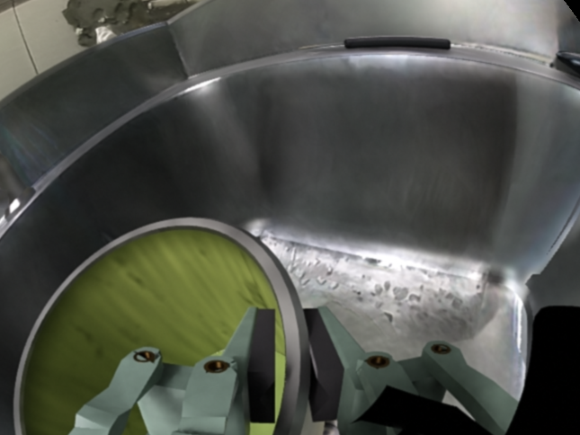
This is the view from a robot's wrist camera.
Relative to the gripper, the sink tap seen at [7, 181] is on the left.
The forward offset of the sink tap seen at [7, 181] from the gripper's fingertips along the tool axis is 43 millimetres.
